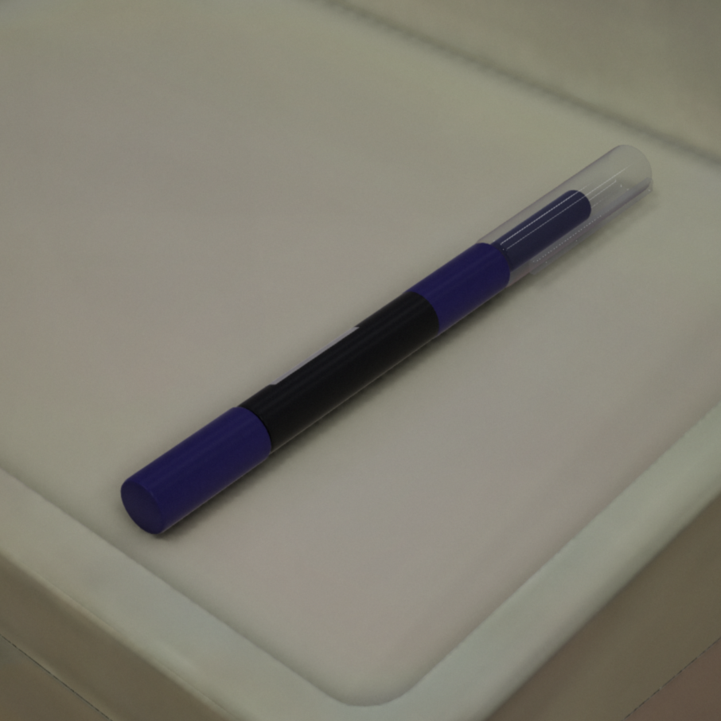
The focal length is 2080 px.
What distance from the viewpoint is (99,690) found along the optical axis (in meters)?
0.323

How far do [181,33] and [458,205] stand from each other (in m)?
0.102

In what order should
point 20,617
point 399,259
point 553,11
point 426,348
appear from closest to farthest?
point 20,617
point 426,348
point 399,259
point 553,11

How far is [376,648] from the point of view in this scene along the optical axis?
32.0cm

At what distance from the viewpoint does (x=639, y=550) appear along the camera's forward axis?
308 mm

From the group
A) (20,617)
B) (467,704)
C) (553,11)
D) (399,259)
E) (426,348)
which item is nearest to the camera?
(467,704)

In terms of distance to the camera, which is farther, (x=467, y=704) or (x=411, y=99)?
(x=411, y=99)

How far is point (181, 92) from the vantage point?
0.466m

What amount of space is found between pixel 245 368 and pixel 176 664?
0.087 meters

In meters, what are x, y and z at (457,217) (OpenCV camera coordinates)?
(0.019, -0.029, 0.420)

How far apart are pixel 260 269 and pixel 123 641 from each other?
0.377 ft

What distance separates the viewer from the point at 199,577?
33.5 cm

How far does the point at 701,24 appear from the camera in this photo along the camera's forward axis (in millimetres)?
420

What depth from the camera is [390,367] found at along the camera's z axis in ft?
1.226

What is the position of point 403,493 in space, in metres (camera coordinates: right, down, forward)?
(0.007, 0.022, 0.350)

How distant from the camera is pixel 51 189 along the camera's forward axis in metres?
0.434

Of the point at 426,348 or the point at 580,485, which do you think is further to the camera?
the point at 426,348

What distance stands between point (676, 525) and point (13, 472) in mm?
117

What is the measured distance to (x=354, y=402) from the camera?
1.217 feet

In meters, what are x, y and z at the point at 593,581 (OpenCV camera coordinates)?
(0.034, 0.032, 0.305)

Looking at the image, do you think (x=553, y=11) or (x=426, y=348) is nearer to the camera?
(x=426, y=348)

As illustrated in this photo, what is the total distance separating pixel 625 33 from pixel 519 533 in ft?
0.456

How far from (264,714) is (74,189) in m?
0.169
